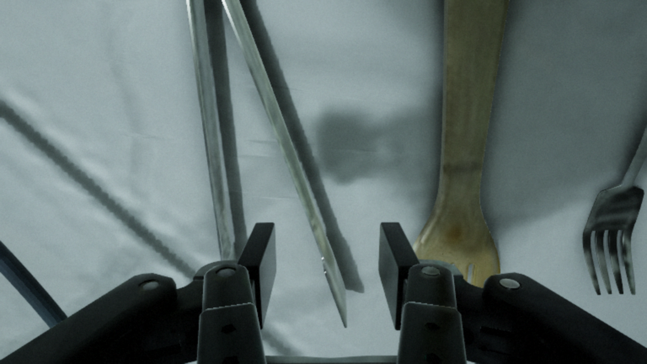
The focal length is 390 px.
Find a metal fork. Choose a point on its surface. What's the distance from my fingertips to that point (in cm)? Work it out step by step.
Where the fingertips would meet: at (327, 244), depth ~ 15.2 cm
Metal fork: at (622, 216), depth ~ 22.9 cm
Forward = object depth - fingertip depth = 22.9 - 15.2 = 7.7 cm
Right of the fingertips ~ 17.3 cm
Down from the fingertips ~ -0.4 cm
Total distance = sqrt(forward**2 + right**2 + down**2) = sqrt(7.7**2 + 17.3**2 + (-0.4)**2) = 18.9 cm
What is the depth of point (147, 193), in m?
0.230
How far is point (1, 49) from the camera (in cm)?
18.7
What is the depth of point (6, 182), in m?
0.227
